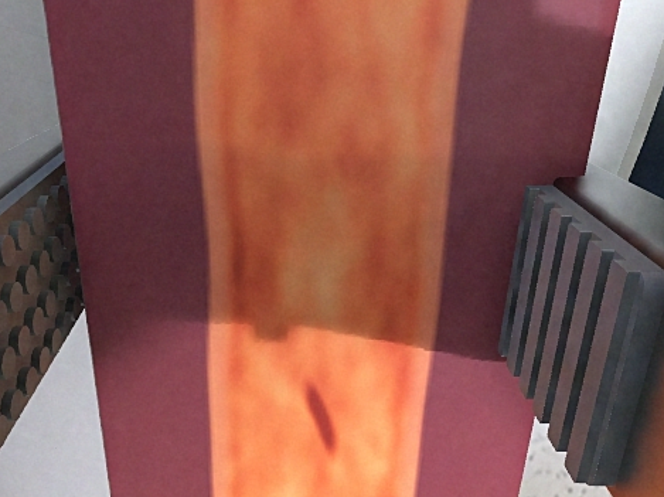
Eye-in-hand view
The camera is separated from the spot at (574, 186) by 0.069 metres.
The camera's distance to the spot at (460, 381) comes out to 0.082 metres.
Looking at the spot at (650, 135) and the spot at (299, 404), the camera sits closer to the spot at (299, 404).
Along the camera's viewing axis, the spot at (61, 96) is 0.063 metres out.
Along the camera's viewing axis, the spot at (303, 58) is 0.063 metres out.
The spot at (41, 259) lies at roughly 0.066 metres from the camera.
